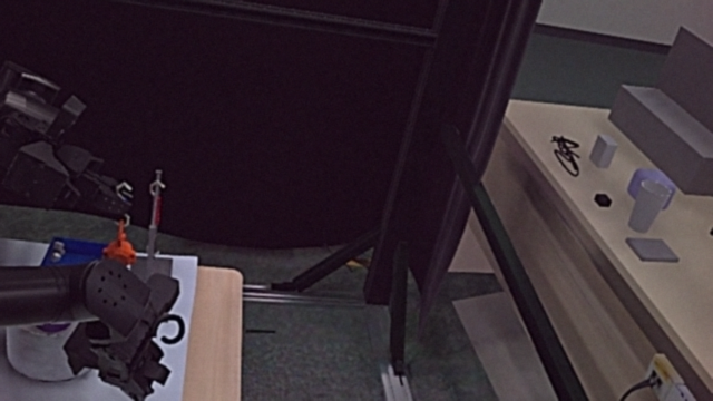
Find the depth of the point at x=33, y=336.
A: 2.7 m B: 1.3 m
B
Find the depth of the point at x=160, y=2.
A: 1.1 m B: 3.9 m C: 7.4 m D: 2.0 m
D
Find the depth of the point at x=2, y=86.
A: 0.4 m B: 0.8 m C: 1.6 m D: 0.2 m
C
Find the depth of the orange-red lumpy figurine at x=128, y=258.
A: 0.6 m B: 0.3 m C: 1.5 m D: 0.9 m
C
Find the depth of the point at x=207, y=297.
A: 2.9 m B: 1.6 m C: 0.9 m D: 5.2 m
B
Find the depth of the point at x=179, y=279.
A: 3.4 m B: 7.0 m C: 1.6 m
C
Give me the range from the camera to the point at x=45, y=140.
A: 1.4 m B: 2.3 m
A
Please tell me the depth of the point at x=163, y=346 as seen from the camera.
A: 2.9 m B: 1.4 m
B
